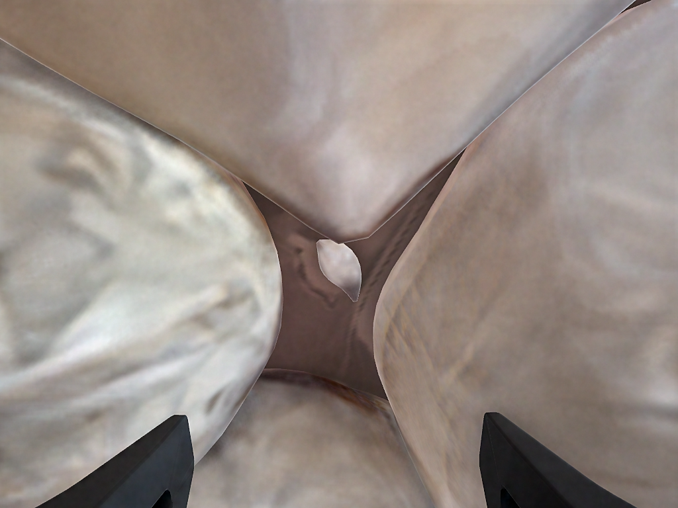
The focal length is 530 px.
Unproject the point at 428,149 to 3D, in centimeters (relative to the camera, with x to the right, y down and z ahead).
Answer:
(2.4, -2.8, 14.1)

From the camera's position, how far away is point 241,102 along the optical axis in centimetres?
12.0

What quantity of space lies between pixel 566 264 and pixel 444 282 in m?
0.041

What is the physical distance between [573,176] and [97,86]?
113mm

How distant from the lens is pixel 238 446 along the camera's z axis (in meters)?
0.199

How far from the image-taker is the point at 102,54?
0.352 feet

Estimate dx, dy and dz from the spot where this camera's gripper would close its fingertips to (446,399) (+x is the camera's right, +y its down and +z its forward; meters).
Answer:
(0.030, 0.001, 0.033)

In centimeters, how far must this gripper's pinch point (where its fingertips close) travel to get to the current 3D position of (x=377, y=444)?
10.6

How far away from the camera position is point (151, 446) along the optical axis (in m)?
0.092

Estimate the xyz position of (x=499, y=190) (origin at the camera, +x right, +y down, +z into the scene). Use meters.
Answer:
(0.045, -0.018, 0.148)

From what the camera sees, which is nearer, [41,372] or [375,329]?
[41,372]

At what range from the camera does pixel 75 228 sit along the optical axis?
12.4cm

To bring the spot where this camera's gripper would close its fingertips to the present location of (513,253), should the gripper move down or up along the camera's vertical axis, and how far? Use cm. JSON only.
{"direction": "up", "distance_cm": 3.9}

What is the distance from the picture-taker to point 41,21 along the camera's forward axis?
0.100 metres

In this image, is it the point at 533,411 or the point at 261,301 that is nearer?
the point at 533,411

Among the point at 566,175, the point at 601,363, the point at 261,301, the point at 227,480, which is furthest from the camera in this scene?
the point at 227,480

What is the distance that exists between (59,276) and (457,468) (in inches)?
4.64

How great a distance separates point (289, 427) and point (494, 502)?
115 mm

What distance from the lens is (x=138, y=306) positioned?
5.22 inches

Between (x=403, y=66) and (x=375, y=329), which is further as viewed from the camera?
(x=375, y=329)

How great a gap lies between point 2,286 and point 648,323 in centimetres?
14.0

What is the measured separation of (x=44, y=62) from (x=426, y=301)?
0.115 m

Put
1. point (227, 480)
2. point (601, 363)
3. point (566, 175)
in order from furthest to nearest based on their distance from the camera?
point (227, 480) > point (566, 175) > point (601, 363)

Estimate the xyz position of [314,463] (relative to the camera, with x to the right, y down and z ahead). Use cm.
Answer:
(-0.9, 7.9, 20.1)

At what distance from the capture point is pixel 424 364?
0.522ft

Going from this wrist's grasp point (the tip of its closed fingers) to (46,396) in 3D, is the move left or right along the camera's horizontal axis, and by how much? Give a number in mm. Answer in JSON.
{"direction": "left", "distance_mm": 69}

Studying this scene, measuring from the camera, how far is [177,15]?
0.325 ft
